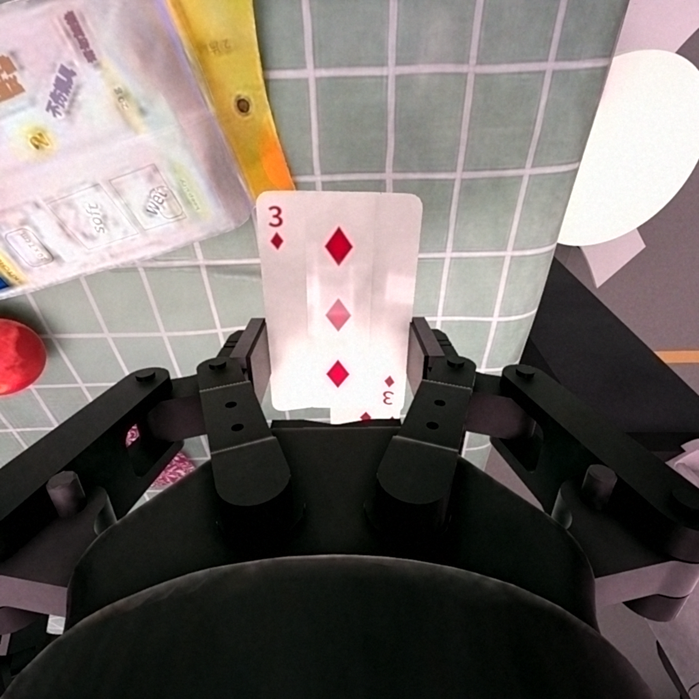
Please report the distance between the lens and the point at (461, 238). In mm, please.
I'd say 240 millimeters.
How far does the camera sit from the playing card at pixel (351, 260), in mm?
I'd say 142 millimeters.
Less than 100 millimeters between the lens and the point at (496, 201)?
No.
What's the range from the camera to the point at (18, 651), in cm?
Close to 21.7 centimeters.
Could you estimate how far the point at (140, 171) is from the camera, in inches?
That's 6.7 inches.
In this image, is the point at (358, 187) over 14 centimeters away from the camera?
Yes.
